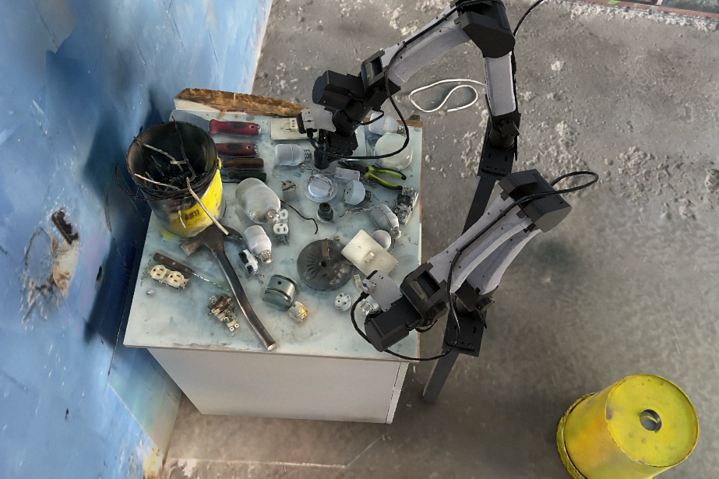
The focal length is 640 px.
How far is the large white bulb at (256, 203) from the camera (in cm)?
140.8
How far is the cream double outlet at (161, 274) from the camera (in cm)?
140.2
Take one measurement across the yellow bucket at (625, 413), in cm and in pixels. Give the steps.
Real span ≈ 43.5 cm
Edge pixels: (564, 465), (691, 401)
Span in pixels = √((691 - 564)² + (465 - 401)²) = 142 px
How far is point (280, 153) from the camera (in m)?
1.467
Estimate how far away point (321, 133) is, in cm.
147.7
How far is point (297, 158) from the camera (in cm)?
148.6
